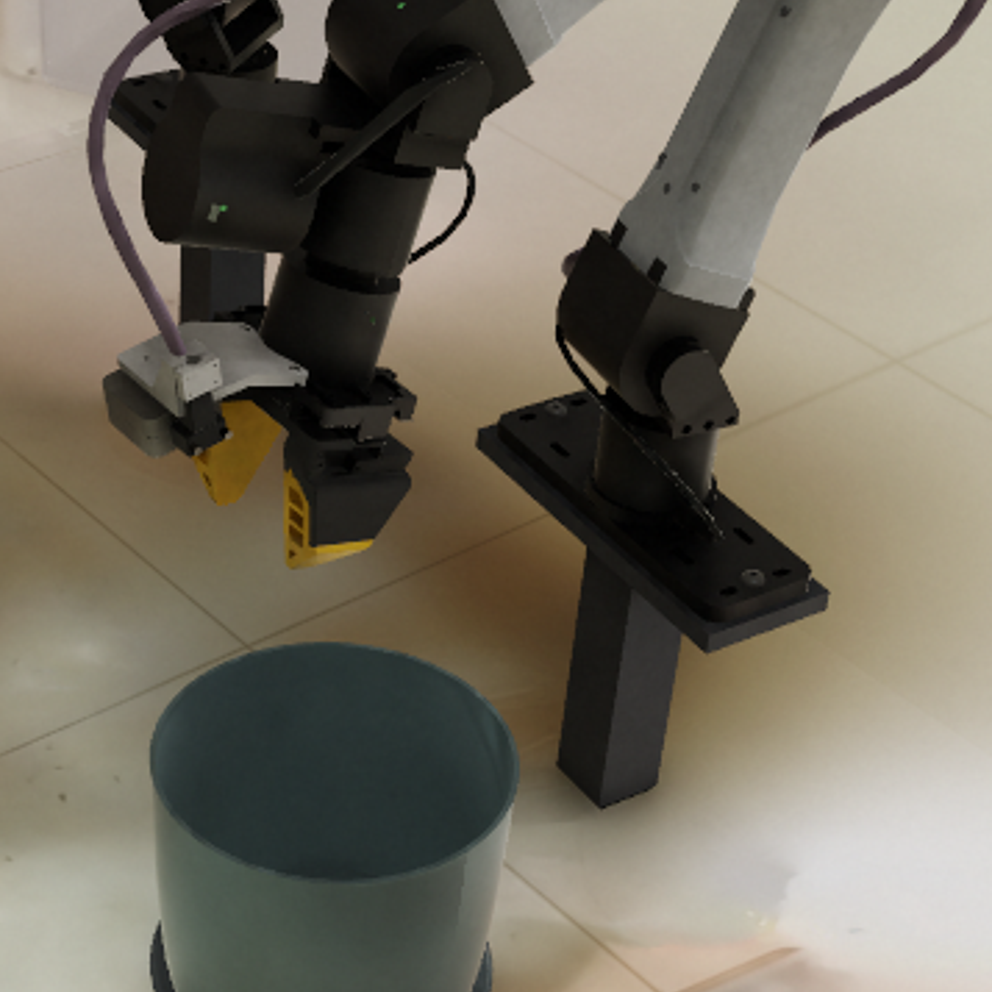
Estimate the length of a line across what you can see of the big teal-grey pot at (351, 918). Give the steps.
Physical size ≈ 16.5 cm
Opposite edges: (155, 860), (502, 860)
Apparent size = 502 - 155 = 347 px
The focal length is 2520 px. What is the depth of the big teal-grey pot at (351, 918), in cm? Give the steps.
Depth = focal length · physical size / apparent size = 2520 · 16.5 / 347 = 119.8 cm
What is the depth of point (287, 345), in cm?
115.4
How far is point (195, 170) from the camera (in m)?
1.07
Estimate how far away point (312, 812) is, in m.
1.34
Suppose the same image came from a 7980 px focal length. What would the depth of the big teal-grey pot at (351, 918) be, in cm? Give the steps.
Depth = focal length · physical size / apparent size = 7980 · 16.5 / 347 = 379.5 cm
